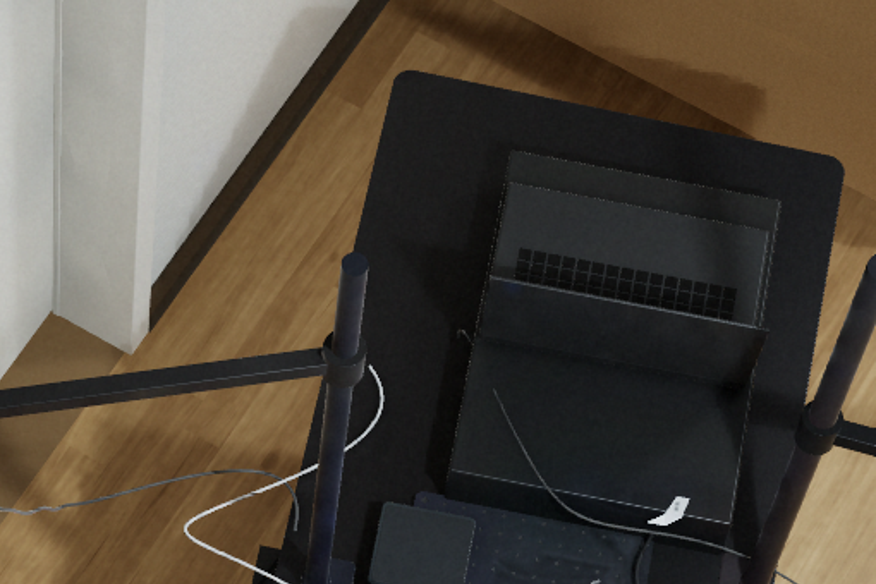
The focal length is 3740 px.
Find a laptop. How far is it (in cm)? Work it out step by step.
Position in the image: (677, 273)
Edges: (493, 260), (757, 310)
Size in pixels = sqrt((757 - 493)^2 + (310 - 260)^2) = 269 px
Real size ≈ 33.9 cm
Depth = focal length * real size / size in pixels = 3740 * 33.9 / 269 = 471.3 cm
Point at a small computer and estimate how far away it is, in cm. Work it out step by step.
Position in the image: (404, 535)
Edges: (374, 547), (468, 566)
Size in pixels = sqrt((468 - 374)^2 + (566 - 547)^2) = 96 px
Real size ≈ 11.8 cm
Depth = focal length * real size / size in pixels = 3740 * 11.8 / 96 = 459.7 cm
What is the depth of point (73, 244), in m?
5.452
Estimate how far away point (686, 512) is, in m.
4.614
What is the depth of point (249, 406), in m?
5.603
